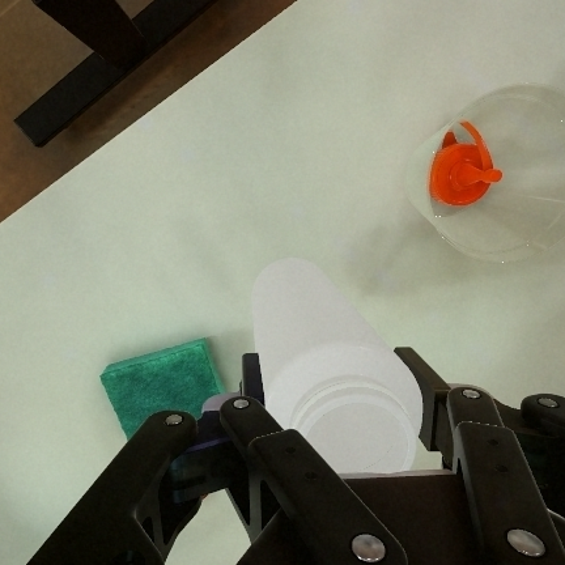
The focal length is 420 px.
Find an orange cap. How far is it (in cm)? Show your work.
Pixel: (463, 178)
Opposite edges: (442, 146), (478, 198)
Apparent size = √((478 − 442)² + (198 − 146)²) = 63 px
Physical size ≈ 4.3 cm
Depth = focal length × physical size / apparent size = 420 × 4.3 / 63 = 28.7 cm
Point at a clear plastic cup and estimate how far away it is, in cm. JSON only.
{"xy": [555, 130], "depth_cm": 23.3}
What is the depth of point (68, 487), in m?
0.362
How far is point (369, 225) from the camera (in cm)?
30.8
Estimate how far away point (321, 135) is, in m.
0.292
